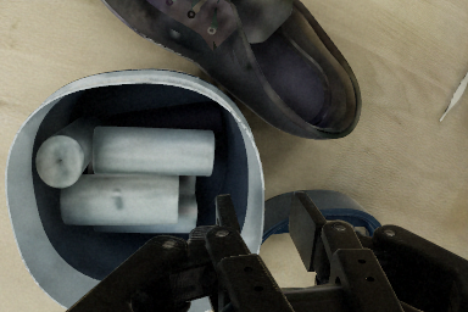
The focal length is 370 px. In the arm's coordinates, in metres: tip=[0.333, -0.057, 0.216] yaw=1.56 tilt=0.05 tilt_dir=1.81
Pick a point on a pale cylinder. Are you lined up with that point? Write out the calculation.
Pale cylinder: at (95, 207)
Where the gripper would land: (224, 148)
Gap right in the image ≈ -0.092 m
Gap up in the image ≈ -0.021 m
Image right, in the arm's axes = (cos(yaw), sin(yaw)) = (cos(1.56), sin(1.56)) = (0.011, 1.000)
Image up, in the arm's axes = (-sin(yaw), cos(yaw)) = (-1.000, 0.011)
Move = gap right · image right + gap up · image up = -0.092 · (0.011, 1.000) + (-0.021) · (-1.000, 0.011) = (0.020, -0.092) m
Goal = tip + move = (0.333, -0.057) + (0.020, -0.092) = (0.353, -0.149) m
Length of the move = √(0.020² + (-0.092)²) = 0.094 m
Lined up (within 0.02 m)? 0.094 ≥ 0.02, so no
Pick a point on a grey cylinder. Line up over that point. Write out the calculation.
Grey cylinder: at (77, 148)
Where the gripper would land: (224, 148)
Gap right in the image ≈ -0.093 m
Gap up in the image ≈ 0.025 m
Image right, in the arm's axes = (cos(yaw), sin(yaw)) = (cos(1.56), sin(1.56)) = (0.011, 1.000)
Image up, in the arm's axes = (-sin(yaw), cos(yaw)) = (-1.000, 0.011)
Move = gap right · image right + gap up · image up = -0.093 · (0.011, 1.000) + 0.025 · (-1.000, 0.011) = (-0.026, -0.093) m
Goal = tip + move = (0.333, -0.057) + (-0.026, -0.093) = (0.307, -0.150) m
Length of the move = √((-0.026)² + (-0.093)²) = 0.097 m
Already lined up (within 0.02 m)? 0.097 ≥ 0.02, so no
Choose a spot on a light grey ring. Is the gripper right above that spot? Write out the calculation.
Light grey ring: at (22, 219)
Where the gripper would land: (224, 148)
Gap right in the image ≈ -0.123 m
Gap up in the image ≈ -0.006 m
Image right, in the arm's axes = (cos(yaw), sin(yaw)) = (cos(1.56), sin(1.56)) = (0.011, 1.000)
Image up, in the arm's axes = (-sin(yaw), cos(yaw)) = (-1.000, 0.011)
Move = gap right · image right + gap up · image up = -0.123 · (0.011, 1.000) + (-0.006) · (-1.000, 0.011) = (0.005, -0.123) m
Goal = tip + move = (0.333, -0.057) + (0.005, -0.123) = (0.338, -0.180) m
Length of the move = √(0.005² + (-0.123)²) = 0.123 m
Lined up (within 0.02 m)? 0.123 ≥ 0.02, so no
